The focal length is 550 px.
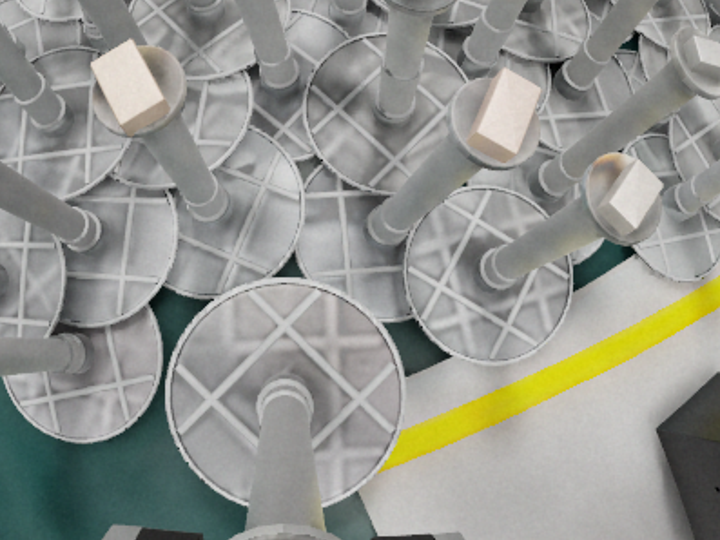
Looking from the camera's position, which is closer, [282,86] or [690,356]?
[282,86]

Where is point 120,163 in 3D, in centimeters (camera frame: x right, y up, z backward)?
(-12.5, 5.8, -26.5)

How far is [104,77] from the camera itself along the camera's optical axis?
13.0 cm

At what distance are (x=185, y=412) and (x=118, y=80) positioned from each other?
0.432ft

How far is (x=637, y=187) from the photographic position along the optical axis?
0.14 metres

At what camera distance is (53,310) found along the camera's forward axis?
0.25 metres

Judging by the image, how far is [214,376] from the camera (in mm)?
206

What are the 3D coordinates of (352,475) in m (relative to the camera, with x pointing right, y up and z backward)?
(-0.002, -0.083, -0.212)

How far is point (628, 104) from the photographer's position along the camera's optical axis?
0.20 m

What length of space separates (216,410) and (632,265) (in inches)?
9.62

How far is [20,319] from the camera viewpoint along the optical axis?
24.8 cm

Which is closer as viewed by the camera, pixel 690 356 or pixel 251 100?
pixel 251 100

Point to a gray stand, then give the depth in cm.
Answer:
(243,381), 20.8 cm

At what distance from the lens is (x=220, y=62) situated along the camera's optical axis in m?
0.28

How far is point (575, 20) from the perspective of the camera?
31.3 cm

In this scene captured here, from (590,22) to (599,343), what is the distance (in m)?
0.20

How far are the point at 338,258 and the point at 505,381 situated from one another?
0.359 feet

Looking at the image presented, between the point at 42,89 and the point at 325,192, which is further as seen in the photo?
the point at 325,192
